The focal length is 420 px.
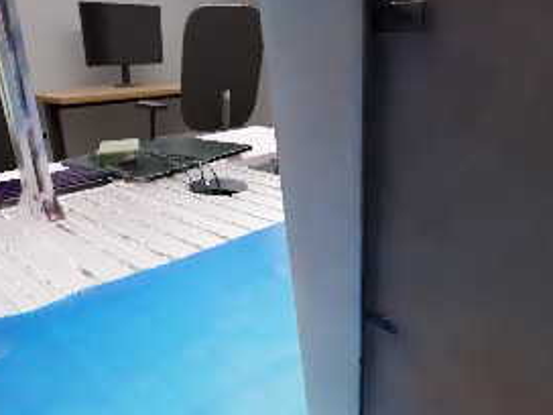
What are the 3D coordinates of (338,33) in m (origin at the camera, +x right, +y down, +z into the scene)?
(0.009, -0.030, 0.088)

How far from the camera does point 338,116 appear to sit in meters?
0.10

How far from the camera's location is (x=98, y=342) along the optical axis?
0.28m

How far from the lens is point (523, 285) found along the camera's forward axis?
0.09 meters

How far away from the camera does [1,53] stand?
445mm

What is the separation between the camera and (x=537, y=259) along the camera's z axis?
8.6 cm

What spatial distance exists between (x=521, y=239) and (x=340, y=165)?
3.7 centimetres

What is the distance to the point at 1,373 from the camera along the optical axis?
9.24 inches

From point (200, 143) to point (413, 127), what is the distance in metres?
0.91

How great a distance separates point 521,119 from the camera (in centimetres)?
7.8

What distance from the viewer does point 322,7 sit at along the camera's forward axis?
0.09 meters

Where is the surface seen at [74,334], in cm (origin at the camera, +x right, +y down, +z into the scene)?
(-15.7, 9.7, 28.3)

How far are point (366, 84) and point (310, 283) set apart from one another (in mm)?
60

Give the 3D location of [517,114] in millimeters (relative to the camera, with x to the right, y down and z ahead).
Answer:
(35, -13, 78)

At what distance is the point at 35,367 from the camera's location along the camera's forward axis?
0.24 m
